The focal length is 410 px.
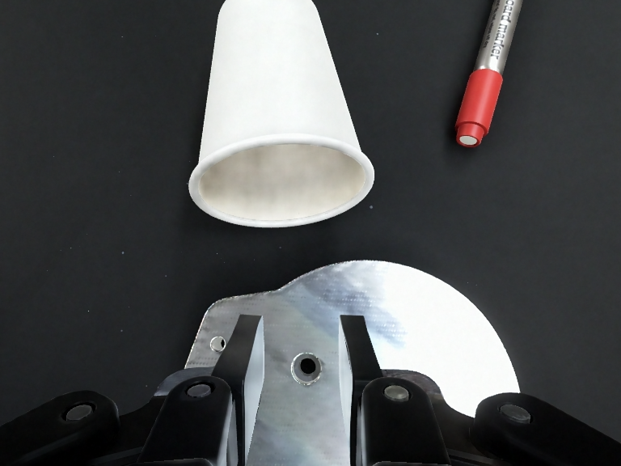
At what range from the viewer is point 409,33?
26.9cm

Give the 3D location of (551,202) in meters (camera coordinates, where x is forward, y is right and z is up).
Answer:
(0.237, 0.141, 0.018)

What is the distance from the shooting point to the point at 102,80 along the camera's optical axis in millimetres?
270

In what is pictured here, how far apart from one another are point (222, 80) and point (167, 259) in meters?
0.109

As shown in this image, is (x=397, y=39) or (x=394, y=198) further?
(x=397, y=39)

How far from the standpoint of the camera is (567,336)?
21.9 centimetres

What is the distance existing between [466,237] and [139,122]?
0.215 metres

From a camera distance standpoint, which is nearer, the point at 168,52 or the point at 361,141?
the point at 361,141

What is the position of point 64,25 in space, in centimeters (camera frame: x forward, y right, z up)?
(28.2, -17.1, 14.4)

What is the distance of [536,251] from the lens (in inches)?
9.08

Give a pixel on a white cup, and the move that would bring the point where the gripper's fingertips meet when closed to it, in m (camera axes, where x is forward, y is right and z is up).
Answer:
(295, 150), offset (0.128, -0.006, 0.083)

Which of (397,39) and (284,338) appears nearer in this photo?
(284,338)

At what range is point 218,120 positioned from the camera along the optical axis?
0.582ft

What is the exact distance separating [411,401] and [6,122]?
1.011 ft

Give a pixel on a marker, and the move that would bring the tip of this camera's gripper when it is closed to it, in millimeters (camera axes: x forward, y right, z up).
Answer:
[509,16], offset (128, 124, 165)

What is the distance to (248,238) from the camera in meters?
0.240

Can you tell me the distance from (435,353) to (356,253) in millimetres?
68

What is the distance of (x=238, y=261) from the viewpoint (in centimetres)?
23.6

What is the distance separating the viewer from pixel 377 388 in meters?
0.075
